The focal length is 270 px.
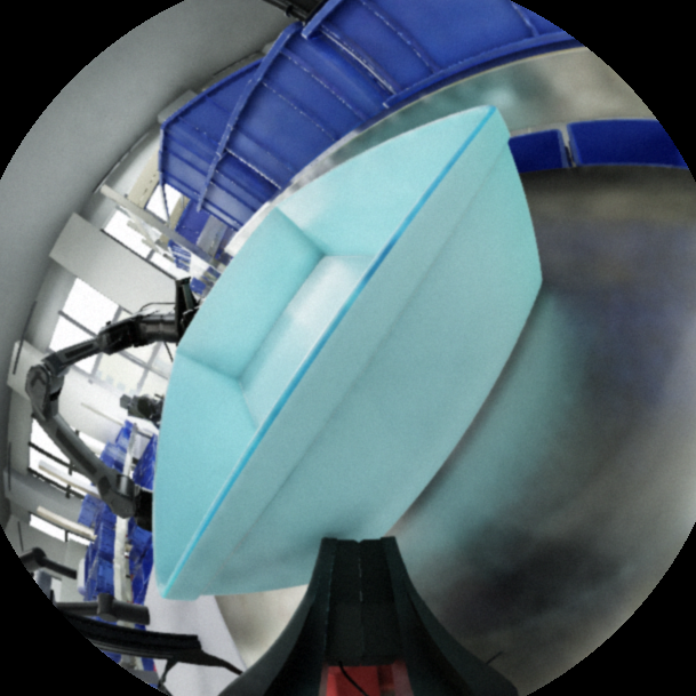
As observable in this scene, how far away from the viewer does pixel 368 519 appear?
9.9 cm

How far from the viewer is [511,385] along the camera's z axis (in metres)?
0.12

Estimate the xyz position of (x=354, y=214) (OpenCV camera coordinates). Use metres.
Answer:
(0.006, -0.120, 0.220)

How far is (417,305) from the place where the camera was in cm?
6.9

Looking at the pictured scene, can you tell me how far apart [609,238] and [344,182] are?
197 mm

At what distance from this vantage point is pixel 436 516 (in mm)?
113

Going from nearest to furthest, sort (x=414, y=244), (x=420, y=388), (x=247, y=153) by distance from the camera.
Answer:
(x=414, y=244) → (x=420, y=388) → (x=247, y=153)

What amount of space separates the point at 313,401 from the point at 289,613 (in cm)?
20.2

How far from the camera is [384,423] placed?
0.258 ft

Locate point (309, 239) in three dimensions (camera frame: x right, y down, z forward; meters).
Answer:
(-0.054, -0.152, 0.351)

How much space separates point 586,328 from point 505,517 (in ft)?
0.34

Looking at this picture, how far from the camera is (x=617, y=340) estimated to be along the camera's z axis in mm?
84

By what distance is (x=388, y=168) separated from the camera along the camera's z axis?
14.2 cm

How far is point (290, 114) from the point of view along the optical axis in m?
0.30

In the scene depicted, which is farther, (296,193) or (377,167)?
(296,193)

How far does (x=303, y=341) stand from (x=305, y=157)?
0.35m

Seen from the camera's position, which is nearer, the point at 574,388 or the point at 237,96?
the point at 574,388

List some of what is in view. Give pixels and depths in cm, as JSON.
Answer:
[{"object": "light turquoise bin", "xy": [311, 453], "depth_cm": 6.6}]
